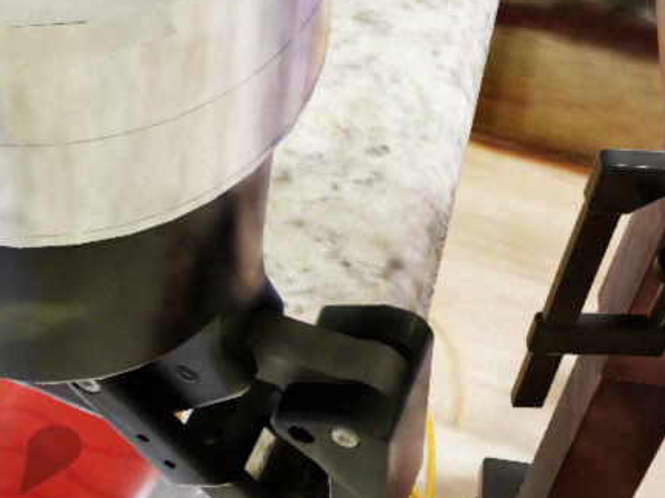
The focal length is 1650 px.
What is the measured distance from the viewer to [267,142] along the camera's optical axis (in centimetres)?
23.5

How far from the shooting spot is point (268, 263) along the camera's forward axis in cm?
52.2

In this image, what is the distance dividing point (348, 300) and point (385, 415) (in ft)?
0.73

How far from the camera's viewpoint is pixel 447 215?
1.838 ft

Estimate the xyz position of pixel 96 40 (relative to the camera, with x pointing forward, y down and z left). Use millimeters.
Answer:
(194, -24, 27)

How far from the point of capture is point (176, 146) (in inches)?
8.57

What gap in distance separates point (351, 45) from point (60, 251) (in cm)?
36.7

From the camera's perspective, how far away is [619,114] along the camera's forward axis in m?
1.91

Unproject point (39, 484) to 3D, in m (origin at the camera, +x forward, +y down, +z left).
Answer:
(0.381, 0.054, 0.068)

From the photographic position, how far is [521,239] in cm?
174.9

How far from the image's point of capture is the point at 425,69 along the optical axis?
59.6cm

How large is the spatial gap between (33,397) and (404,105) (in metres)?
0.23

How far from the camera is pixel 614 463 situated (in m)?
1.08

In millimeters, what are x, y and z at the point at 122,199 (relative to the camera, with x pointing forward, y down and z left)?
(222, -7, 28)

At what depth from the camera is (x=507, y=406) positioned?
1.59m
